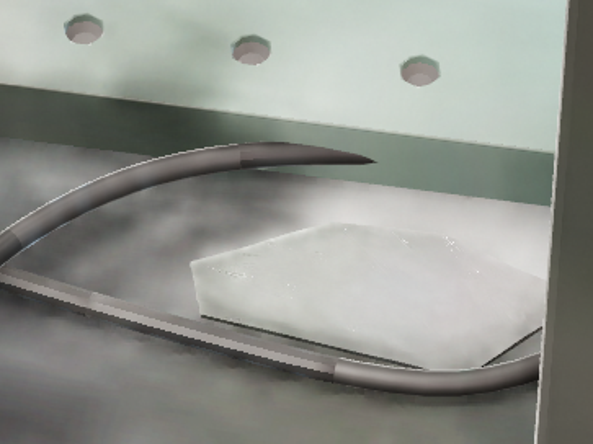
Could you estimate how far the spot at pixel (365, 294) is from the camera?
It's roughly 568 millimetres from the lens.
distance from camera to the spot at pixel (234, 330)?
Somewhere near 565 millimetres.
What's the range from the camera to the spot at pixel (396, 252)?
573 millimetres from the camera.
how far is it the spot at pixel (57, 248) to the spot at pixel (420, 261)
About 53 millimetres, straight-line.
